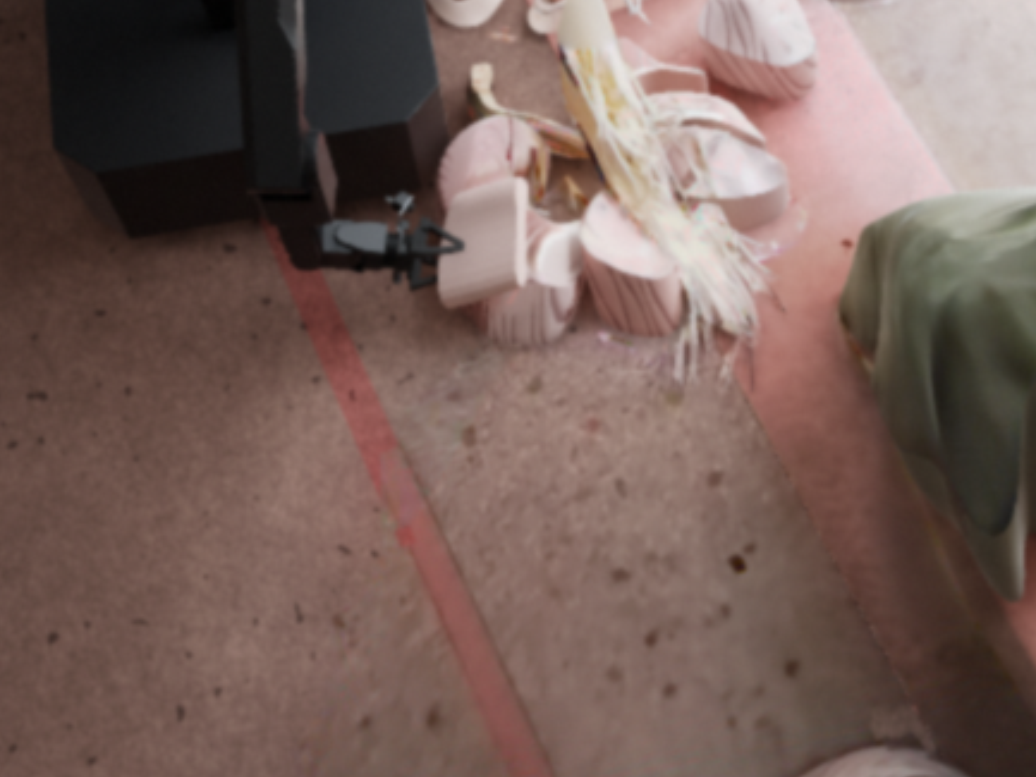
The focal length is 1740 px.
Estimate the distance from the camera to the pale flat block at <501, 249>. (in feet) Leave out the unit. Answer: 9.0
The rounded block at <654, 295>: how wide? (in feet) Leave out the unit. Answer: 0.5
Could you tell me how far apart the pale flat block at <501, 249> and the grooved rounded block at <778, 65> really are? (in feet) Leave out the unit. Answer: 1.9
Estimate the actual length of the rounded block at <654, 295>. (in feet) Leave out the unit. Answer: 0.7
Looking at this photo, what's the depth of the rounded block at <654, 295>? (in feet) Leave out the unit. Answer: 9.2
